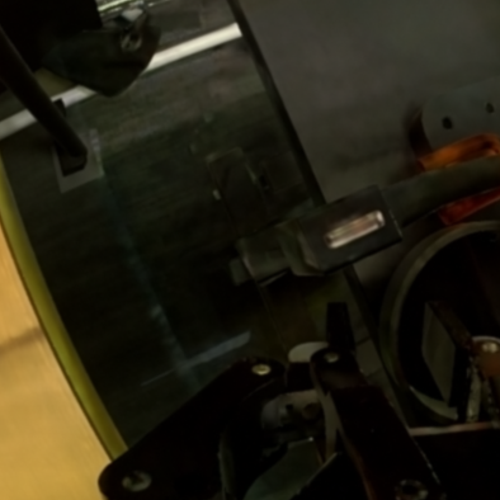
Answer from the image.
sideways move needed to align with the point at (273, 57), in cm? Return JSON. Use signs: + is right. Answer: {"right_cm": -4.0}
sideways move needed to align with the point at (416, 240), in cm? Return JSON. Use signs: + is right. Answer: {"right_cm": 1.9}
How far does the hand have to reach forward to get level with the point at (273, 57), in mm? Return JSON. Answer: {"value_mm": 45}
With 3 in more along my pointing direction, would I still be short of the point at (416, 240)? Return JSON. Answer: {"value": false}
